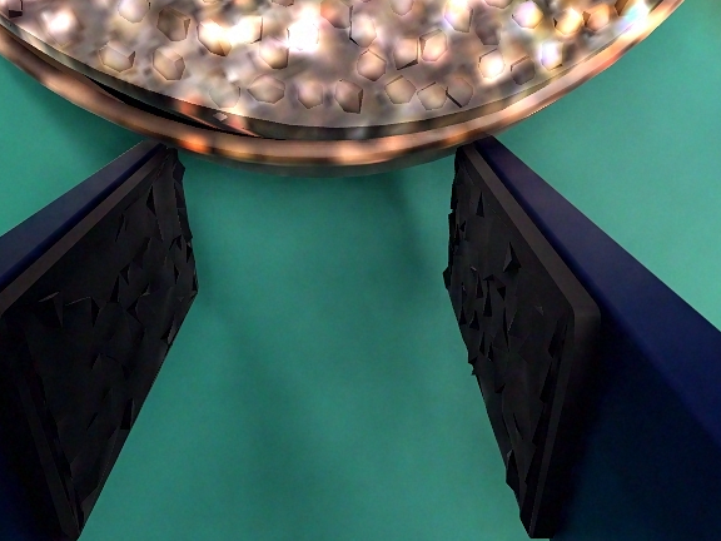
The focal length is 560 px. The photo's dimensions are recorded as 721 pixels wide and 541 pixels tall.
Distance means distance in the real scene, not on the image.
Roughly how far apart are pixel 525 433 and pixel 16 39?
0.269ft

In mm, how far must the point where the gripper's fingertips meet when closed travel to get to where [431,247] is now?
35

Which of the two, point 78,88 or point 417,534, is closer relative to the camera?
point 78,88

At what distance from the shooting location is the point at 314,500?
0.121 metres

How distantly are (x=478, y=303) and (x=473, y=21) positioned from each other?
0.036m

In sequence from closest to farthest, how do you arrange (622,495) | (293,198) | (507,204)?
(622,495)
(507,204)
(293,198)

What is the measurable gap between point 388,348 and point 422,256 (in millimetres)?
21

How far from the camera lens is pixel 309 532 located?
12.1cm

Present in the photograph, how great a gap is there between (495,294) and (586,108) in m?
0.073

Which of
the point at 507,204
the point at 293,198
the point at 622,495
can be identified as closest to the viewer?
the point at 622,495

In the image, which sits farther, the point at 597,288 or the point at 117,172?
the point at 117,172

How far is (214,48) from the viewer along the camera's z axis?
0.212 feet

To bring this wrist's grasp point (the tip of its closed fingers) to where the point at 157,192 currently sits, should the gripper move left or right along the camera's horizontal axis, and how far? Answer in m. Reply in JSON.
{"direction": "left", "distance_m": 0.021}

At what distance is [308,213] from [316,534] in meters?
0.069

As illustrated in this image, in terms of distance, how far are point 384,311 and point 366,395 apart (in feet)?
0.060

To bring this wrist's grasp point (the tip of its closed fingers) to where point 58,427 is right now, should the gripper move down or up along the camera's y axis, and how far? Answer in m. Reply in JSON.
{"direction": "down", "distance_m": 0.022}

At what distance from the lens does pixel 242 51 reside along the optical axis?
0.066 metres

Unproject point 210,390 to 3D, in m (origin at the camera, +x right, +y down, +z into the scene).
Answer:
(-0.032, 0.026, 0.120)

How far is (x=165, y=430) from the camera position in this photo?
0.120 metres

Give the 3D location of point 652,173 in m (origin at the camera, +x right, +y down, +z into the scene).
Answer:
(0.061, -0.020, 0.120)

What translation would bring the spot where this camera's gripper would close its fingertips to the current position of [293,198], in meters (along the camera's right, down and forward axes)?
(-0.008, -0.007, 0.027)

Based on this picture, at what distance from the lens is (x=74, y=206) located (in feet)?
0.199

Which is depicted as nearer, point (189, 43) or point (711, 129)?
point (189, 43)

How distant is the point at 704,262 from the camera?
4.76 inches

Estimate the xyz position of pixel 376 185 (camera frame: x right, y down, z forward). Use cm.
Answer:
(0.3, -1.8, 11.9)

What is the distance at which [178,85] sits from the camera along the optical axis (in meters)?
0.065

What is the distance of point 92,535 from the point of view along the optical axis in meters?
0.120
